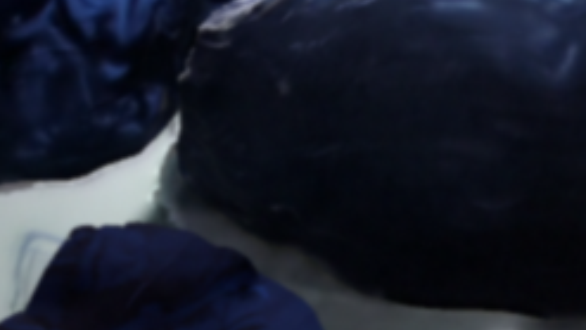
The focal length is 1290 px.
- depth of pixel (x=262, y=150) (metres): 1.68
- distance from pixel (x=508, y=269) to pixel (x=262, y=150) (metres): 0.36
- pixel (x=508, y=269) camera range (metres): 1.52
